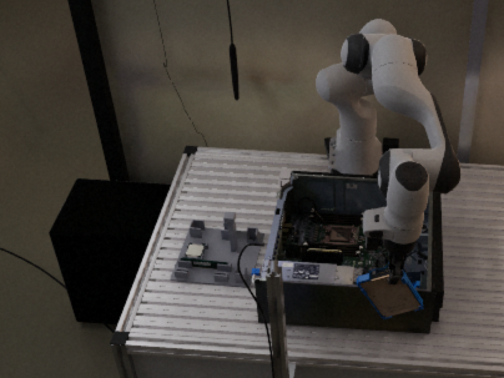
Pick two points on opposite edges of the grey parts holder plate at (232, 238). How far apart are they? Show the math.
Physical span ≈ 20.9 cm
Edge pixels: (207, 284), (233, 212)
Span in the image = √((233 - 207)² + (284 - 212)²) = 77 px
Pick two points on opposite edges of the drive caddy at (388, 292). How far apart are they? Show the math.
Physical span ≈ 11.6 cm
Edge pixels: (368, 298), (413, 286)
Span in the image = √((413 - 368)² + (298 - 286)²) = 47 px
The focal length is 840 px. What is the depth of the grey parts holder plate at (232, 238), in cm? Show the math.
Distance = focal length · physical span / span in the image = 840 · 20.9 / 77 = 228.0 cm
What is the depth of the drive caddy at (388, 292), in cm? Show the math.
Distance = focal length · physical span / span in the image = 840 · 11.6 / 47 = 207.3 cm
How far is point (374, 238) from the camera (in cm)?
184.8
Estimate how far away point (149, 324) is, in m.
2.208
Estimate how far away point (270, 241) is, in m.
2.218
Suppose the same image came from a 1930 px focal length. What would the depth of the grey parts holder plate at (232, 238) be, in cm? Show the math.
Distance = focal length · physical span / span in the image = 1930 · 20.9 / 77 = 523.9 cm
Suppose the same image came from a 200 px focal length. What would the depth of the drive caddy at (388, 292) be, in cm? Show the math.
Distance = focal length · physical span / span in the image = 200 · 11.6 / 47 = 49.4 cm
